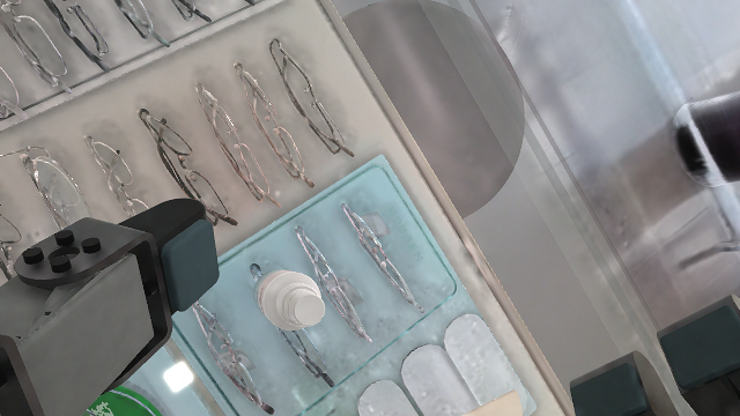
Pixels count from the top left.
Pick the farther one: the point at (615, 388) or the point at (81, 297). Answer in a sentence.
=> Comparing the point at (615, 388) with the point at (81, 297), the object at greater depth is the point at (615, 388).
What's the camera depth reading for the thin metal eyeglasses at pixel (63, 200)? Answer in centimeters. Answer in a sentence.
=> Looking through the camera, the thin metal eyeglasses at pixel (63, 200) is about 27.3 centimetres away.
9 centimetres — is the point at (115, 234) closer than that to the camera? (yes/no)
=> No
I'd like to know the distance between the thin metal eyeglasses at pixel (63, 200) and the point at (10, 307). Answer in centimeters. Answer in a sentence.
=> Measured point to point, the thin metal eyeglasses at pixel (63, 200) and the point at (10, 307) are 19.4 centimetres apart.
